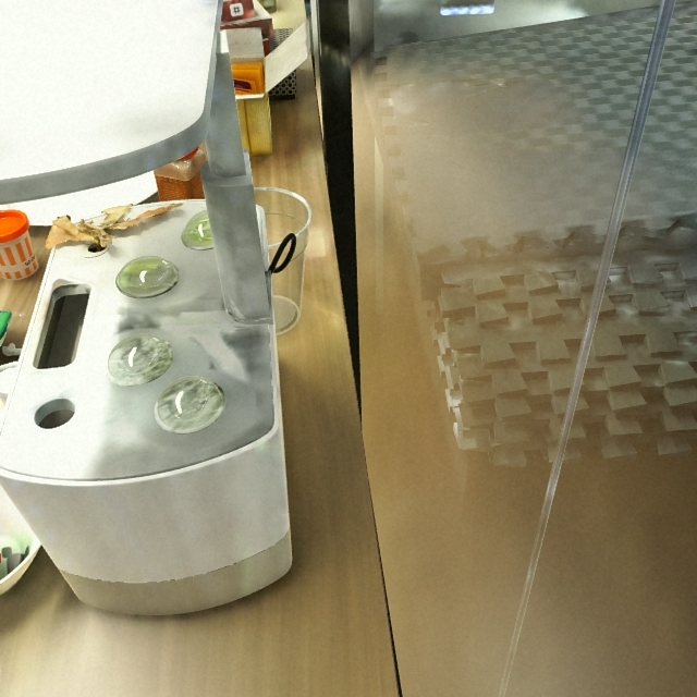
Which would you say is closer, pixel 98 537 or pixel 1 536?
pixel 98 537

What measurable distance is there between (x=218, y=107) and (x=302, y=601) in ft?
0.995

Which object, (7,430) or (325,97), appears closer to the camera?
(7,430)

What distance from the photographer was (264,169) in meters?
0.898

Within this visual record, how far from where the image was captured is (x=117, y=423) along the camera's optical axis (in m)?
0.401

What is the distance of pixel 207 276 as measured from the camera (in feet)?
1.626

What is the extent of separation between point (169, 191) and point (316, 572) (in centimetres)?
43.3

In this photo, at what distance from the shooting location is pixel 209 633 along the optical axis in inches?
18.35

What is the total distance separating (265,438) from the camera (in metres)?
0.389

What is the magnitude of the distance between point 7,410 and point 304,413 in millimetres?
243

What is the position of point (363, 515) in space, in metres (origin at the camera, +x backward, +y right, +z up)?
(-0.527, 0.010, -0.117)

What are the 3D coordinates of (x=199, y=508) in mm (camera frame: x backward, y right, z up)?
(-398, -79, -85)

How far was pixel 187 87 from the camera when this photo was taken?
0.307 metres

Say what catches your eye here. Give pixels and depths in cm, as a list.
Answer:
- dried plant (60, 230): 54.0 cm
- white planter appliance (173, 81): 31.3 cm
- yellow open box (277, 68): 89.5 cm
- orange striped tub (14, 257): 72.9 cm

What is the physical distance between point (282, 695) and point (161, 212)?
1.097 feet

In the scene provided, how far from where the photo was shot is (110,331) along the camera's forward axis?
0.459 meters

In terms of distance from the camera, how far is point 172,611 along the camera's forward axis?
466 mm

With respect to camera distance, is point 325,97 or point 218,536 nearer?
point 218,536
